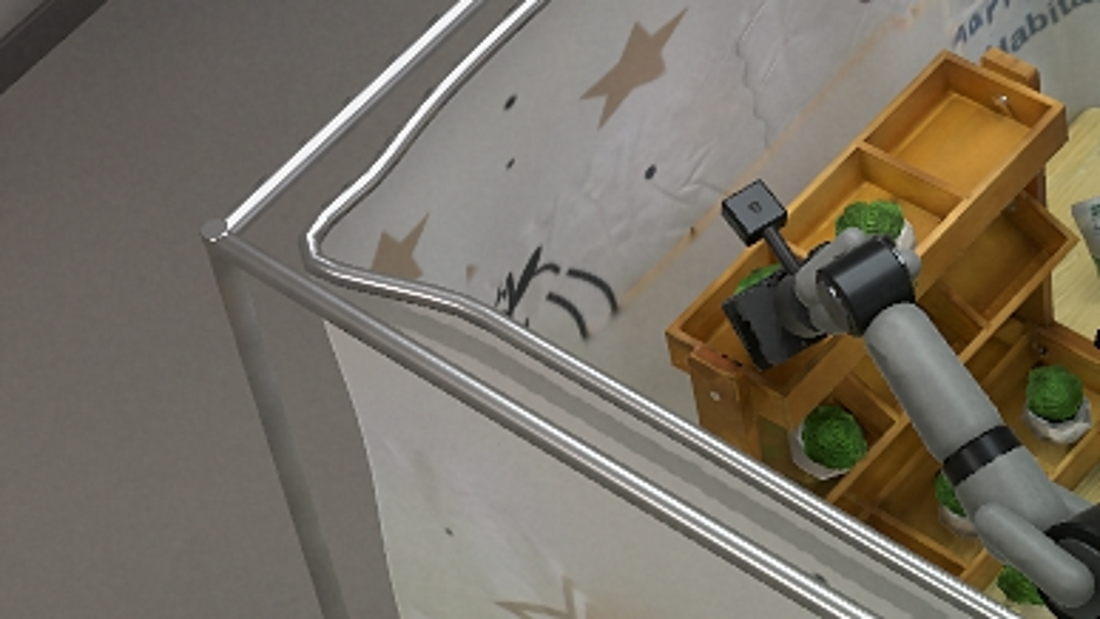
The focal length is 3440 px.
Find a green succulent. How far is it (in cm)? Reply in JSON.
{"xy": [811, 441], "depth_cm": 308.0}
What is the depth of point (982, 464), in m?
2.66
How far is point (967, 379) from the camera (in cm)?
269.5
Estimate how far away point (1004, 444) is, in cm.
266.8
